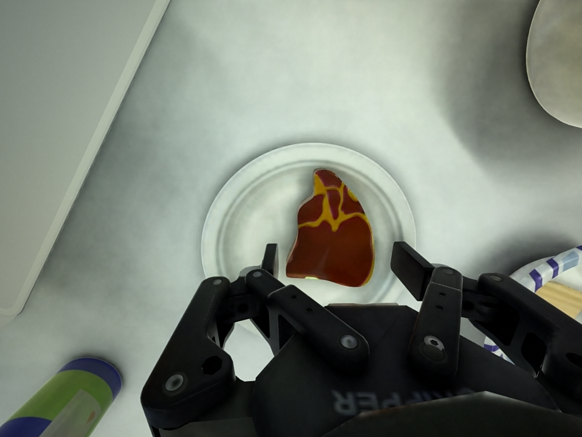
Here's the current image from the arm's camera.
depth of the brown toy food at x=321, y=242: 16 centimeters.
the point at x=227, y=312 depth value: 11 centimeters.
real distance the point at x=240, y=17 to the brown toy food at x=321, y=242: 15 centimeters.
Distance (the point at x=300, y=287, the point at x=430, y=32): 19 centimeters.
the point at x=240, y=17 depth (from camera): 14 centimeters.
